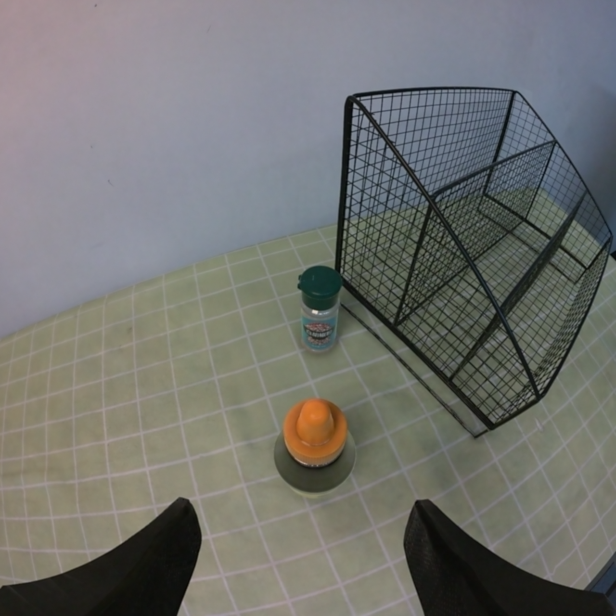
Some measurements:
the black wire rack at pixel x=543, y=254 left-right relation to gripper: right
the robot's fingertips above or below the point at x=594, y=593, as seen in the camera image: above
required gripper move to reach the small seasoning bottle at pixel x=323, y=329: right: 2 cm, up: 3 cm, forward: 22 cm
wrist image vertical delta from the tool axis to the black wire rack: up: 10 cm
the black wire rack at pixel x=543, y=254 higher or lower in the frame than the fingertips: higher
